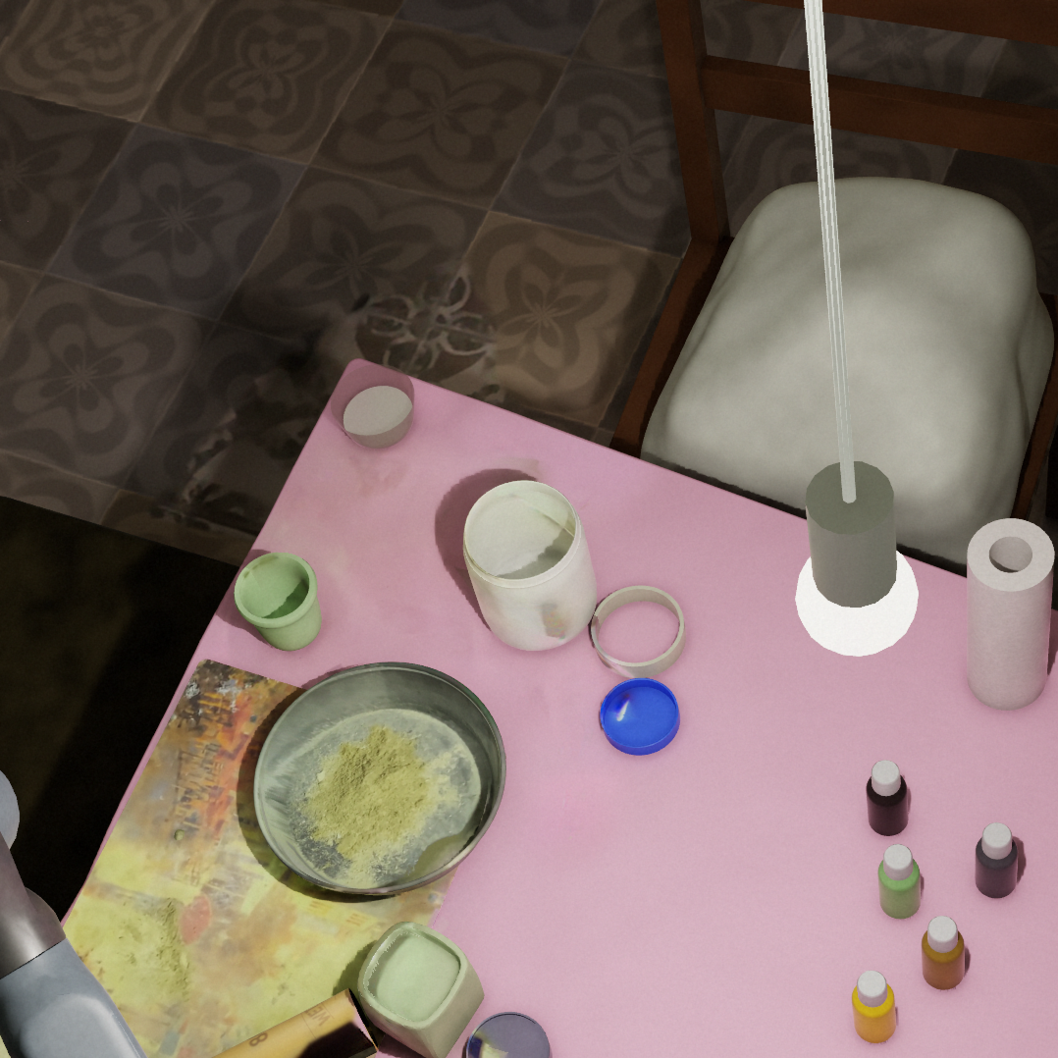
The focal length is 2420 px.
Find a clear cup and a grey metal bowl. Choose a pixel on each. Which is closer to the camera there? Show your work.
Clear cup: pixel (367, 390), depth ~ 237.2 cm
Grey metal bowl: pixel (381, 822), depth ~ 213.9 cm
Compare the depths: 213.9 < 237.2
Answer: grey metal bowl
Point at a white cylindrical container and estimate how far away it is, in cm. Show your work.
Position in the image: (535, 553)
Opposite edges: (508, 481), (550, 648)
Size in pixels = sqrt((550 - 508)**2 + (648 - 481)**2) = 172 px
True size ~ 15.8 cm
Distance from the camera = focal length * true size / size in pixels = 2420 * 15.8 / 172 = 222.3 cm
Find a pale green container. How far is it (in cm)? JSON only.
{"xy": [411, 966], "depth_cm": 198.9}
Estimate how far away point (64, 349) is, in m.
3.40
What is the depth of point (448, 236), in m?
3.38
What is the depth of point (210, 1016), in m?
2.09
